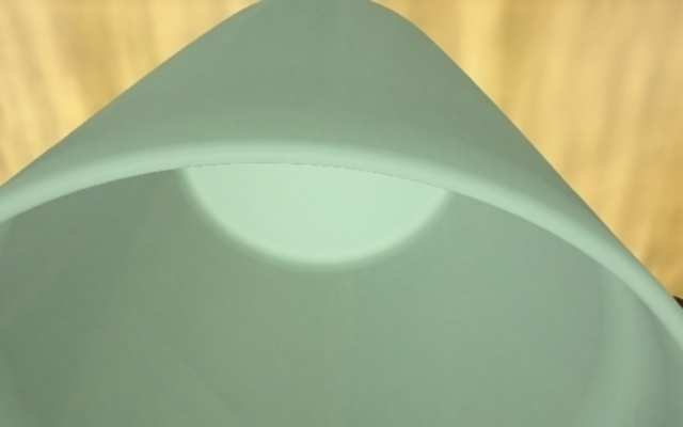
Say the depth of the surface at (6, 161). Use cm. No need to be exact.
14 cm

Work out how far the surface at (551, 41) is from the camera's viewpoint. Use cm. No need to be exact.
13 cm

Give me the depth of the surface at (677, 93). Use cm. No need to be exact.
14 cm

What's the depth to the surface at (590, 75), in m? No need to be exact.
0.13 m

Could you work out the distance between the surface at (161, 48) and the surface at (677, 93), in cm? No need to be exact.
11 cm

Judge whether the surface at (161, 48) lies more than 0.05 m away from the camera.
Yes

